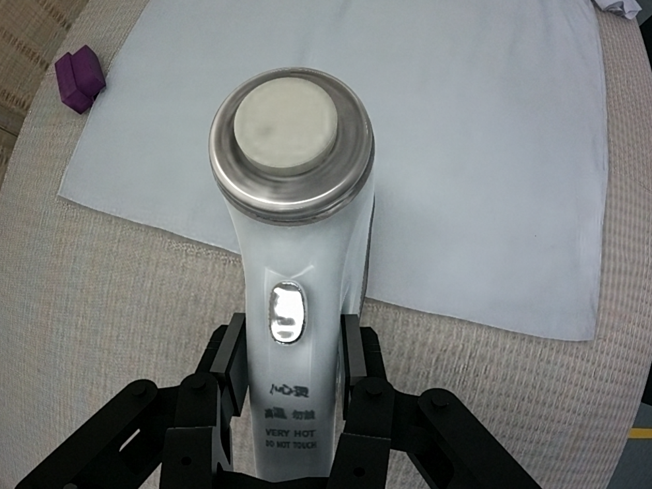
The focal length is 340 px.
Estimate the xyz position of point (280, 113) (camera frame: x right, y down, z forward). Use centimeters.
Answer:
(-1.3, -3.8, 9.3)

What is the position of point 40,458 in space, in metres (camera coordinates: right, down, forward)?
(-0.304, 0.228, 0.219)

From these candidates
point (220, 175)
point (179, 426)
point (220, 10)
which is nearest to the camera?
point (179, 426)

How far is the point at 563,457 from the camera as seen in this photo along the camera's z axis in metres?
0.211

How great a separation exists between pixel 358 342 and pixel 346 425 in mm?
37

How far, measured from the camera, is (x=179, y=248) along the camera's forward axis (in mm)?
238

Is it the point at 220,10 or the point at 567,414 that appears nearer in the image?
the point at 567,414

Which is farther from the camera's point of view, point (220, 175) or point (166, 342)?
point (166, 342)

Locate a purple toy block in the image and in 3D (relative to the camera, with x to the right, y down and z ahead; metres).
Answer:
(74,82), at (-0.226, -0.146, 0.223)

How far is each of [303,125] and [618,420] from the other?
1.217ft

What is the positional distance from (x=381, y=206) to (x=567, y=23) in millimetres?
311

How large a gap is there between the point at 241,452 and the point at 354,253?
190 millimetres

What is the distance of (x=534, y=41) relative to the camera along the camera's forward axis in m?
0.247

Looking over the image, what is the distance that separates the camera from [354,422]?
0.080 metres

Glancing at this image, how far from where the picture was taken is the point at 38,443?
221 mm

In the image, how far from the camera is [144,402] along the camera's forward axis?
0.266ft

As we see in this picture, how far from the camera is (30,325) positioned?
0.234 metres

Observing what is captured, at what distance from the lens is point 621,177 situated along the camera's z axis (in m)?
0.234
